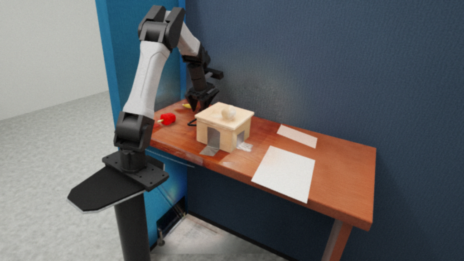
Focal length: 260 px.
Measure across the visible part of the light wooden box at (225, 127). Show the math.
Actual size ≈ 20.3 cm
Opposite edges: (196, 119), (249, 134)
Size in pixels = sqrt((249 - 196)^2 + (134 - 119)^2) = 55 px
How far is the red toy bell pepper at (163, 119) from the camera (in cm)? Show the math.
Actual size ≈ 7.3 cm
Opposite edges: (157, 121), (175, 117)
Size in pixels = sqrt((175 - 157)^2 + (121 - 117)^2) = 18 px
Distance = focal length * actual size / size in pixels = 260 * 7.3 / 18 = 105.4 cm
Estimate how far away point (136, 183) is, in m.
0.655
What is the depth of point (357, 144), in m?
0.967
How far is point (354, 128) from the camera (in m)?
0.964
